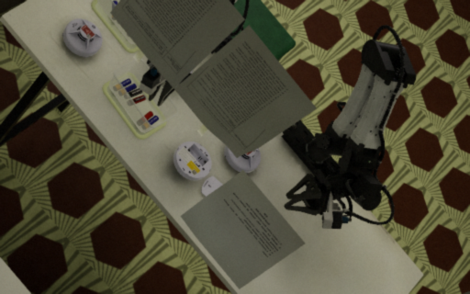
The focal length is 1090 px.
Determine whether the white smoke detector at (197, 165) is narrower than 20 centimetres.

yes

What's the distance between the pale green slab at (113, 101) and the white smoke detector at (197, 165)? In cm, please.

25

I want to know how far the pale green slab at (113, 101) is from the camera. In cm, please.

261

